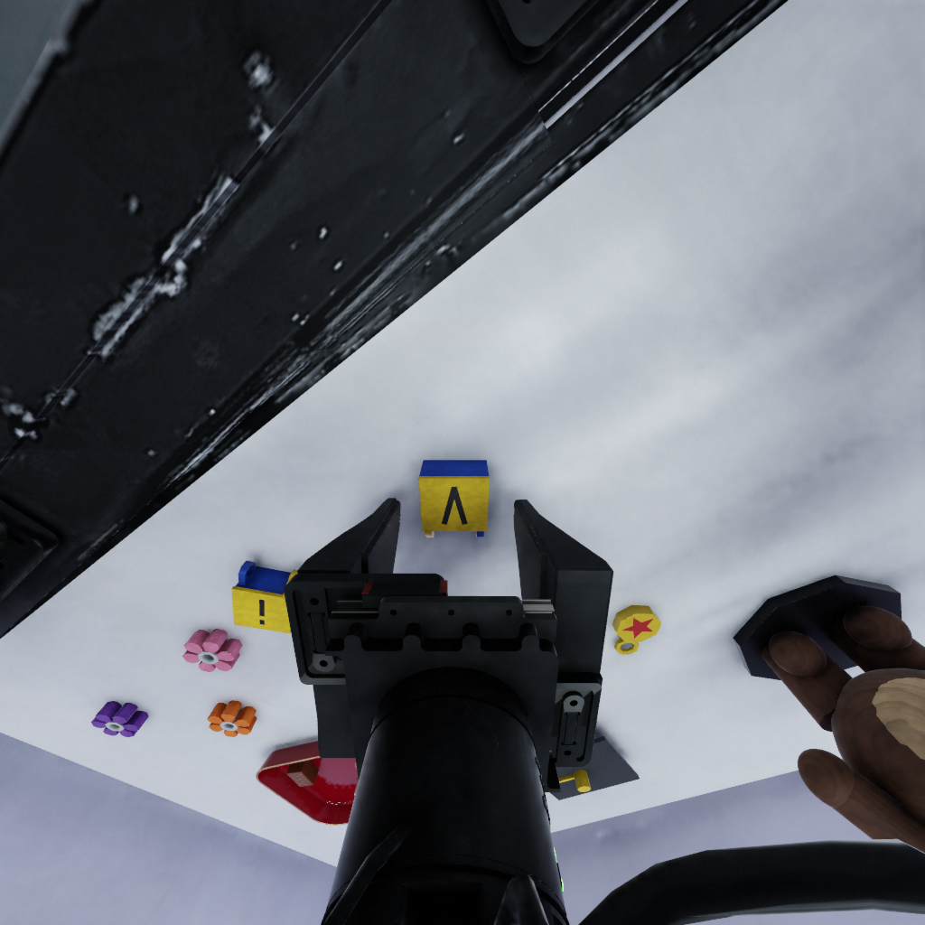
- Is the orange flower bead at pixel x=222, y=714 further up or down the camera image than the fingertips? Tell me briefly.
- The orange flower bead at pixel x=222, y=714 is further down in the camera image.
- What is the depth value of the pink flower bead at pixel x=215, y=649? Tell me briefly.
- 28.7 cm from the camera.
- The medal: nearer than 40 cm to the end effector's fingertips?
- yes
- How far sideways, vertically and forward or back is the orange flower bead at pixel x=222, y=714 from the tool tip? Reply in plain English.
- Should be 24.3 cm to the left, 24.9 cm down and 5.9 cm forward.
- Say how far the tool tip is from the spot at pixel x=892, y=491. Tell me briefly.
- About 31.2 cm.
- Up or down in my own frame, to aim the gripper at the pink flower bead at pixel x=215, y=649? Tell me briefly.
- Shift down.
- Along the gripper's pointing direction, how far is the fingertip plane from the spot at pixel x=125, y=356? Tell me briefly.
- It's 1.3 cm.
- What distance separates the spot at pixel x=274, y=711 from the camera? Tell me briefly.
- I'd say 35.5 cm.
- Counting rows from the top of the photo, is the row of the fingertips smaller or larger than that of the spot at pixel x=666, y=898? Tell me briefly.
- The row number is smaller for the fingertips.
